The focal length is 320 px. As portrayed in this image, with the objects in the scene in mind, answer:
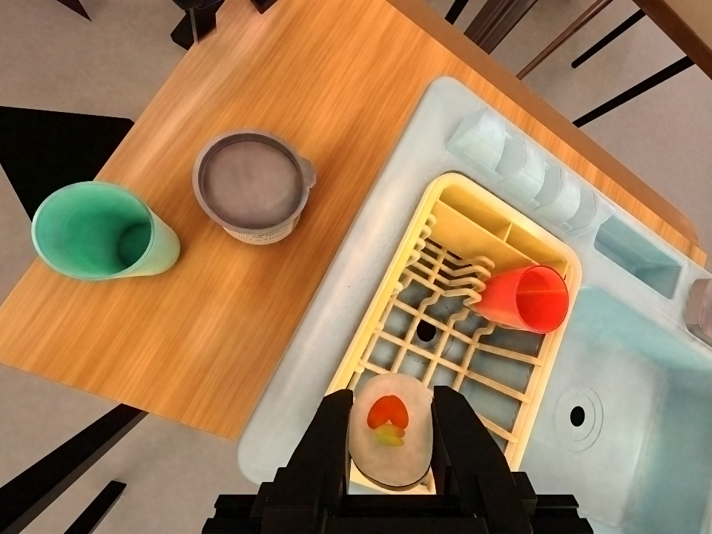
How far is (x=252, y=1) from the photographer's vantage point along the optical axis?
26.3 cm

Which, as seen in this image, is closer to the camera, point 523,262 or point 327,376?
point 327,376

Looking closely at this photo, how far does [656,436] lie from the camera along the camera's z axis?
11.43 inches

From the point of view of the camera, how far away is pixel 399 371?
0.789 feet

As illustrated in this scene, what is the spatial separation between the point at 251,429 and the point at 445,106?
0.726ft

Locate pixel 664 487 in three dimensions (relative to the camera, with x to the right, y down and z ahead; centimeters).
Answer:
(28.5, 20.4, 26.9)

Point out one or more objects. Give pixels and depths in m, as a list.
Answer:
- yellow dish rack (459, 208): 0.217 m
- red cup (514, 290): 0.185 m
- green cup (104, 223): 0.210 m

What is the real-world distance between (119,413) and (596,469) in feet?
2.165

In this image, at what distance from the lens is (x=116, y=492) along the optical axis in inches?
30.98

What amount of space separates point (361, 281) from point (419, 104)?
0.121m

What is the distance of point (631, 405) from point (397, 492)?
0.909 ft

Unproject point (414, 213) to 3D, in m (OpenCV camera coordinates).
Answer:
(0.037, -0.033, 0.194)

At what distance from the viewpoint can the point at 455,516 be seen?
8.7 centimetres

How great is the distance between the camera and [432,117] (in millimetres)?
202

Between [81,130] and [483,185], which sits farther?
[81,130]

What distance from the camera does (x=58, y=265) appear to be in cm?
16.9

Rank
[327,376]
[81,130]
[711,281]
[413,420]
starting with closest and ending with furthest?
[413,420] < [327,376] < [711,281] < [81,130]

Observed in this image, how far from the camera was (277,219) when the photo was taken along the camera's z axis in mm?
211
